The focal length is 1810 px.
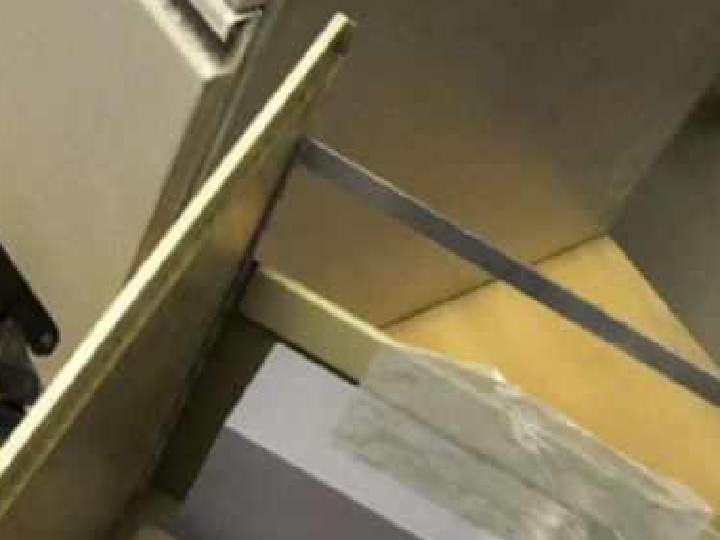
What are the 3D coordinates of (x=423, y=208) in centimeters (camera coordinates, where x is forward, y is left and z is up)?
(67.7, -2.4, 2.3)

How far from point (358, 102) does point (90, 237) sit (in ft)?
0.489

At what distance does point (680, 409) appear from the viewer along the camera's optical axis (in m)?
1.210

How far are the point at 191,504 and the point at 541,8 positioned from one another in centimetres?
37.5

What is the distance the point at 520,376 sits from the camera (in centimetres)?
117.8

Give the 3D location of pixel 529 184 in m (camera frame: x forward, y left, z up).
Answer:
(1.124, -0.106, 0.053)

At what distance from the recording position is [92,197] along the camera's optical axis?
0.892 metres

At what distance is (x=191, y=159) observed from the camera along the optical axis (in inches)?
33.01

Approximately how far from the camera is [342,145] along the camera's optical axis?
92.2cm

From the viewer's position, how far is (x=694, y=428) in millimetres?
1202

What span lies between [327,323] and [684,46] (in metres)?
0.453

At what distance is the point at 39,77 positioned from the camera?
0.897 meters

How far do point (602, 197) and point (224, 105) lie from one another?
18.32 inches

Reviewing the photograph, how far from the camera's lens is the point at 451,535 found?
653 millimetres

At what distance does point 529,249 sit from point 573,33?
25.3 centimetres

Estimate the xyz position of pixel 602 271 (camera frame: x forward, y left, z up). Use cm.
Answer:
(127.0, -17.1, -0.1)

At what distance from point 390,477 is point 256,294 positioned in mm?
120

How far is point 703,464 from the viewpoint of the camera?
3.884 feet
